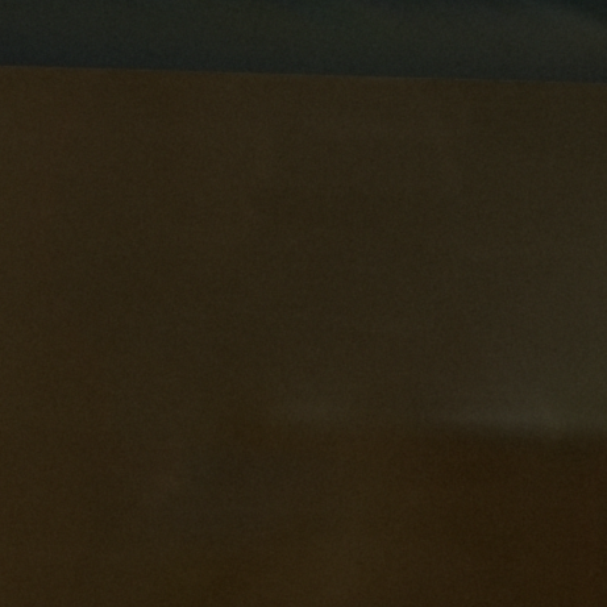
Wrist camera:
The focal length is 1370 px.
<question>What's the range from the camera to the point at [348, 511]?</question>
<answer>Roughly 0.892 m from the viewpoint.</answer>
<question>What's the range from the camera to the point at [78, 470]?</question>
<answer>That's 0.913 m.</answer>
<question>Depth of the point at [105, 536] from the viewer?</question>
<answer>About 0.900 m.</answer>
<question>What distance separates the point at [30, 291] from the camera?</question>
<answer>0.951 m from the camera.</answer>
<question>How far is the point at [348, 511] from the point at [208, 479]?</question>
<answer>About 0.093 m.</answer>
<question>How far off is the point at [461, 460] from whoever took this picture?</question>
<answer>Maybe 0.895 m.</answer>
<question>For this image, determine the depth of the point at [583, 116].</question>
<answer>Its depth is about 0.956 m.</answer>
<question>What's the range from the camera to the point at [208, 479]?</question>
<answer>0.905 m from the camera.</answer>
